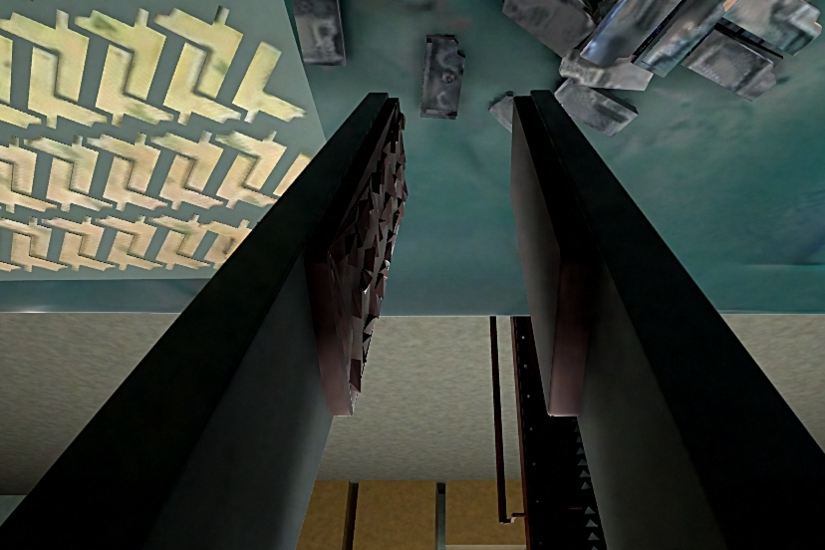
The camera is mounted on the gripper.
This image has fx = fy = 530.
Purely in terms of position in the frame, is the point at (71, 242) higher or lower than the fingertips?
lower

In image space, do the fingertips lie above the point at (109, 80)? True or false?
false

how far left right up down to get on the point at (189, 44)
left: 5.9 cm / up: 1.4 cm

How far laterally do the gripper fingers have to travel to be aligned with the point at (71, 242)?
left: 12.8 cm

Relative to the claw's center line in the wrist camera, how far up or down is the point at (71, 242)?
down: 5.3 cm

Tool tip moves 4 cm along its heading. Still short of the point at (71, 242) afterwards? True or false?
true

